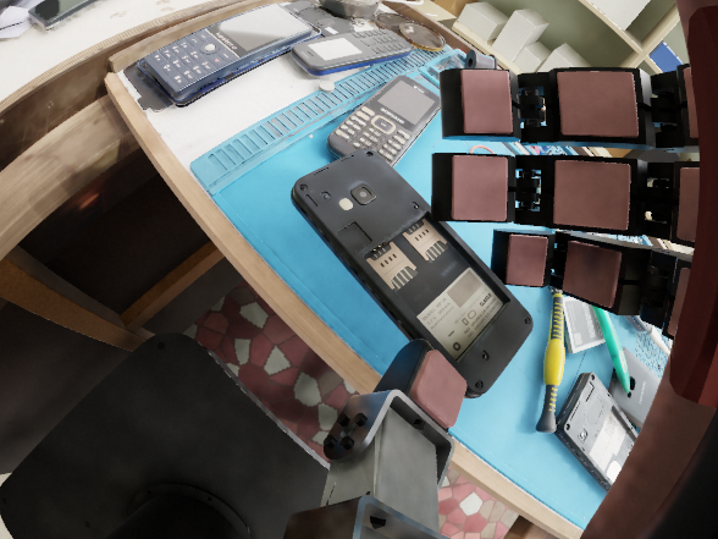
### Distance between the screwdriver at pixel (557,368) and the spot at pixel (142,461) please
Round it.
0.54 m

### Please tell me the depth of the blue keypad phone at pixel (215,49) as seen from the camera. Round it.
0.19 m

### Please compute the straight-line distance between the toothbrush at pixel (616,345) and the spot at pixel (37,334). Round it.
0.66 m

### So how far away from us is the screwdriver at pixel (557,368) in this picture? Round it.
0.18 m

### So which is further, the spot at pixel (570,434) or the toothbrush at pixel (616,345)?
the toothbrush at pixel (616,345)

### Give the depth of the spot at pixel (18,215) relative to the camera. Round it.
0.15 m

